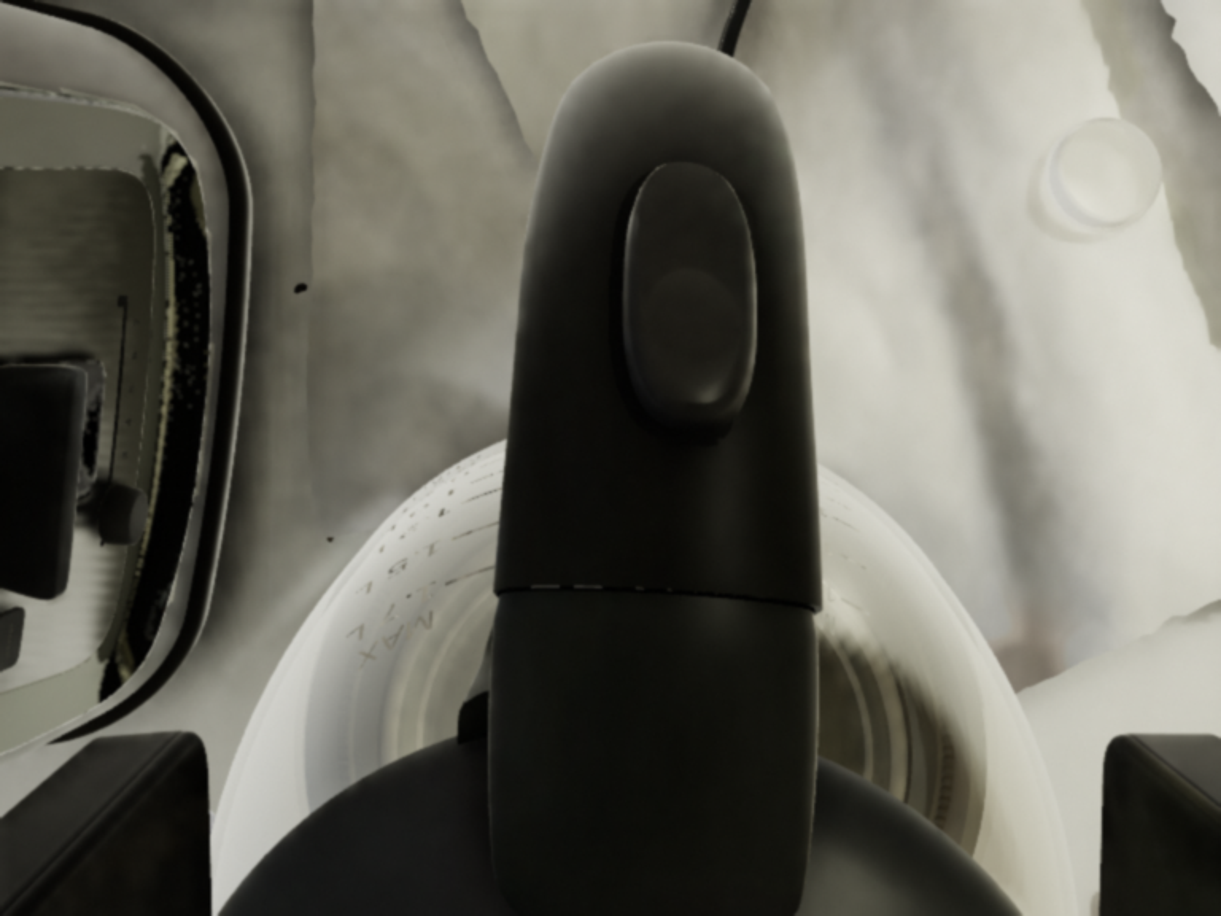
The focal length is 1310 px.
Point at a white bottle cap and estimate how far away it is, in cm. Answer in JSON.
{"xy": [1085, 182], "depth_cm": 30.1}
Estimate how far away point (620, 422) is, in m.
0.134
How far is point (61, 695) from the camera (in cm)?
27.7
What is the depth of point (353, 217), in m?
0.331
